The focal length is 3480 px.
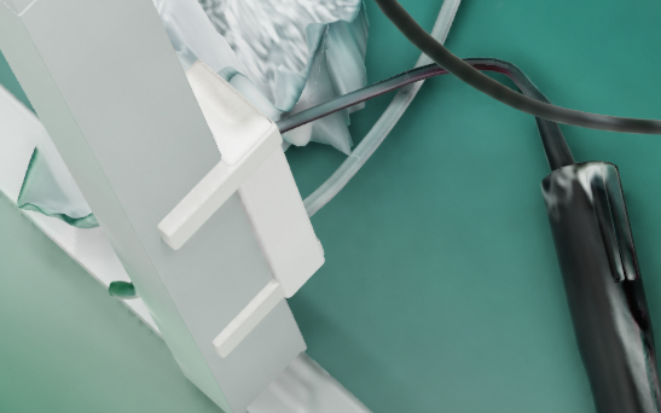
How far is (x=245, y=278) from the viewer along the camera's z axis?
5.226 feet

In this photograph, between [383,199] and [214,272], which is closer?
[214,272]

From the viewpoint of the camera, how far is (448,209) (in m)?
1.738

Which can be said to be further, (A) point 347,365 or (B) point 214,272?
(A) point 347,365

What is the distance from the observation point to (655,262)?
1714 millimetres

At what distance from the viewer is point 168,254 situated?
1502 mm

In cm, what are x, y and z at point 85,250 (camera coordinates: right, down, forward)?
(-12.4, 2.2, 175.1)

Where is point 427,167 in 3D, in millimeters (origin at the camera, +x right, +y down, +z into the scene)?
(49, -20, 1747)

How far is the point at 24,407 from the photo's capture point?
68.37 inches

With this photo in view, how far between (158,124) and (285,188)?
14.7 centimetres

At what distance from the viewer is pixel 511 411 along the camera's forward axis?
169.7 cm

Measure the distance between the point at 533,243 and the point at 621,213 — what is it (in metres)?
0.061

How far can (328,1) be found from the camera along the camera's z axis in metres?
1.770

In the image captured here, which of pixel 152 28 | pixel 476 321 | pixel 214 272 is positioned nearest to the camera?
pixel 152 28

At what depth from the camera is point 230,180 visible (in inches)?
58.28

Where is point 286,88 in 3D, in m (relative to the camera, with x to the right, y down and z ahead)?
(-0.021, -0.058, 1.711)

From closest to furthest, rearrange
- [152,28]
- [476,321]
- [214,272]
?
[152,28] → [214,272] → [476,321]

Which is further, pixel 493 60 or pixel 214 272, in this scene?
pixel 493 60

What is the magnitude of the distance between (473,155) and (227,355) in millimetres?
186

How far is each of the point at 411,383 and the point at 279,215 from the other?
0.604 feet

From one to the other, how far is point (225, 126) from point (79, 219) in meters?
0.250

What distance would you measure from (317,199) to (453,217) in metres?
0.087

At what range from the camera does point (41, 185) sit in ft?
5.675
